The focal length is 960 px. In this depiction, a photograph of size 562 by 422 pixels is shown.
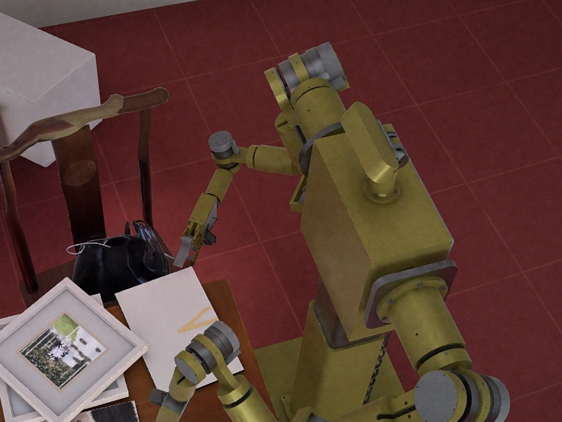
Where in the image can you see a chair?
(75, 169)

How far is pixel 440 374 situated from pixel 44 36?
218.6 cm

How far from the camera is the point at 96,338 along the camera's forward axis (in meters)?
2.142

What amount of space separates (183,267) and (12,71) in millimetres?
1232

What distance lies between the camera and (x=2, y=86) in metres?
3.157

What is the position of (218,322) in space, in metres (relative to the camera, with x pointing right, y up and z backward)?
(-0.111, -0.197, -1.705)

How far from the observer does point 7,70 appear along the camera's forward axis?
3198 millimetres

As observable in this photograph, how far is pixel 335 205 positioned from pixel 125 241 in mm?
850

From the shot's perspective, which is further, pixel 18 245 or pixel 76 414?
pixel 18 245

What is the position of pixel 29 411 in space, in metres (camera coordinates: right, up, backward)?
(-0.537, -0.429, -2.057)

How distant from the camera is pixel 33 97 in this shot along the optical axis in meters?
3.136

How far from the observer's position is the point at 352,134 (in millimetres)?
1680

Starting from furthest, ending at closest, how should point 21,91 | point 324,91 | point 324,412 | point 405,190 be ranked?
1. point 21,91
2. point 324,412
3. point 324,91
4. point 405,190

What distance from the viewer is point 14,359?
6.881 feet

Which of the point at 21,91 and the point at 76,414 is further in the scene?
the point at 21,91

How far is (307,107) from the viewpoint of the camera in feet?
6.565

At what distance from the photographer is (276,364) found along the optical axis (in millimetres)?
2695

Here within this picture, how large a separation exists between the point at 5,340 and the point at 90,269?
398 millimetres
